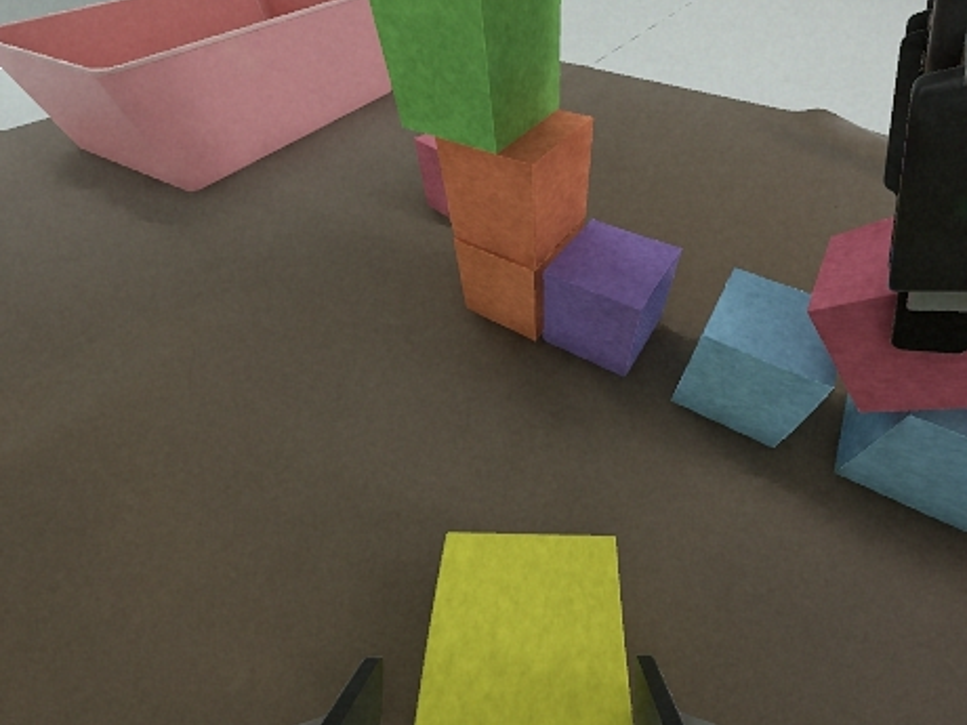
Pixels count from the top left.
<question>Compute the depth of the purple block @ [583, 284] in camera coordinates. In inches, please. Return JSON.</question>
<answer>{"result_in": 9.3}</answer>
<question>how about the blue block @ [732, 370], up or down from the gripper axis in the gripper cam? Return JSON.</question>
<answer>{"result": "up"}</answer>
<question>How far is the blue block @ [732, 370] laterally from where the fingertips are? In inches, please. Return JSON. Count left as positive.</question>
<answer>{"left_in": -4.3}</answer>
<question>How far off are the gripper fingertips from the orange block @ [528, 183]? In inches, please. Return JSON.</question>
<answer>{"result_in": 8.0}</answer>
